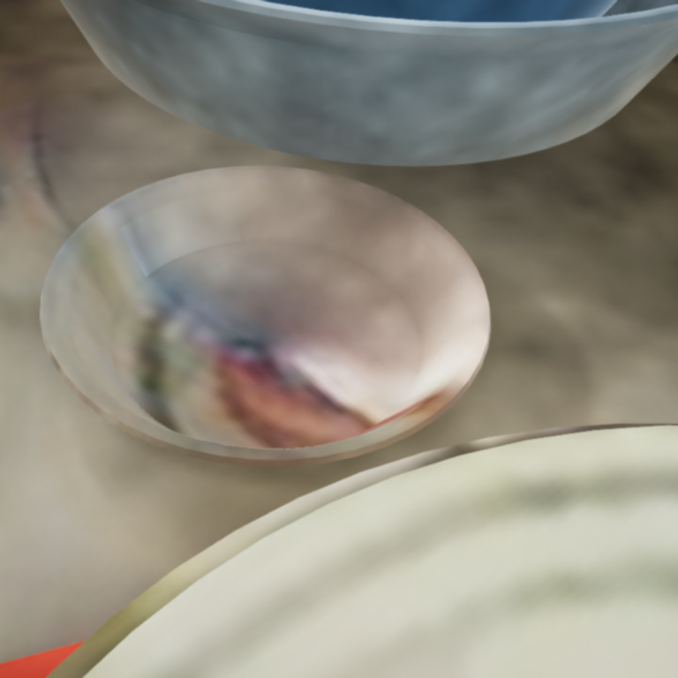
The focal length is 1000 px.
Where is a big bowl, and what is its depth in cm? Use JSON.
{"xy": [597, 63], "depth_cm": 23.5}
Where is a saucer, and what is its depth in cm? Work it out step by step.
Position in the image: (208, 328)
Edge pixels: (39, 316), (490, 316)
Span in the image = 490 - 39 = 451 px
Physical span ~ 9.8 cm
Distance = focal length * physical span / span in the image = 1000 * 9.8 / 451 = 21.7 cm
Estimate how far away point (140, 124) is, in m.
0.306
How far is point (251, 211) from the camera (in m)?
0.258
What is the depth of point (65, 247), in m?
0.229
